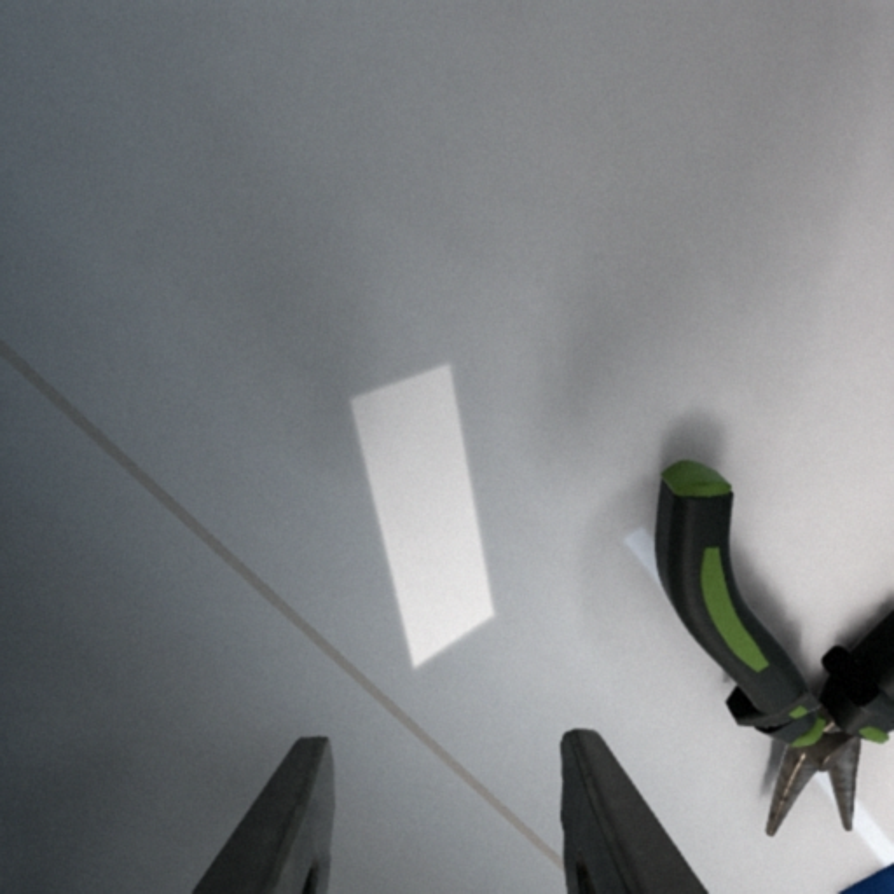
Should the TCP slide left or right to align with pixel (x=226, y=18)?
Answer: I'm going with left.
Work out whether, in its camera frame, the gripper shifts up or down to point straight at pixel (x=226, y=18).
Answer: That's a move up.
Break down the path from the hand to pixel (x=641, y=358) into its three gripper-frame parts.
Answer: 4.0cm right, 4.6cm up and 5.6cm forward from the fingertips.
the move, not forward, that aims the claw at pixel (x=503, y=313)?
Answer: Approximately 1.2cm right and 5.5cm up.
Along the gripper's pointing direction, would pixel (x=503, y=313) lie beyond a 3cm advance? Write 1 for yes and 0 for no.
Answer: 1
